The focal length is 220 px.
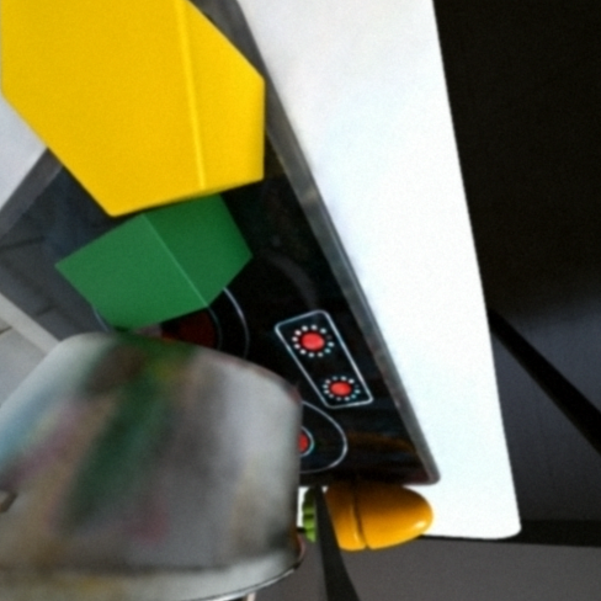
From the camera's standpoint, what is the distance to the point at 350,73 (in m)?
0.065

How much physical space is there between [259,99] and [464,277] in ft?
0.303

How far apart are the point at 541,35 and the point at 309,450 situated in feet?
2.469

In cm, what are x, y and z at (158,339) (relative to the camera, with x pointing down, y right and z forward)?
(1.2, -4.4, 6.8)

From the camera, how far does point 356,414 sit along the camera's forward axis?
0.136 meters

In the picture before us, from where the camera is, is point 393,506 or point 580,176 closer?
point 393,506

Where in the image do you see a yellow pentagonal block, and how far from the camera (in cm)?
(187, 89), 3.6 cm

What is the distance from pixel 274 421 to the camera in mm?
74

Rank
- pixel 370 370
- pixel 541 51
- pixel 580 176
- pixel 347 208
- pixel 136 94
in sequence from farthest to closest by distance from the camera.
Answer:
pixel 580 176 → pixel 541 51 → pixel 370 370 → pixel 347 208 → pixel 136 94

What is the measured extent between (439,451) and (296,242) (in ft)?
0.547

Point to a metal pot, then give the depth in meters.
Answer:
[118, 508], 0.045 meters

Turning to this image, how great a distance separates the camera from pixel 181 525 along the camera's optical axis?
0.047 metres

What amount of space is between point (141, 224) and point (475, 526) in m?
0.324

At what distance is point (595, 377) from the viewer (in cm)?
74.2

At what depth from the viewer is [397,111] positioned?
6.7 centimetres

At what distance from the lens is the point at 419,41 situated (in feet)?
0.197

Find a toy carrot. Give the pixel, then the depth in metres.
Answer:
(382, 509), 0.149 metres

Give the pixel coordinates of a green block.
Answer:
(173, 262)

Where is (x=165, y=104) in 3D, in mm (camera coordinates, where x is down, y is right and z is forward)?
(-33, -23, 38)

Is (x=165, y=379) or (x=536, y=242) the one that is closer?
(x=165, y=379)

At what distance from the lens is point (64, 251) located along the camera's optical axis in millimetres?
108
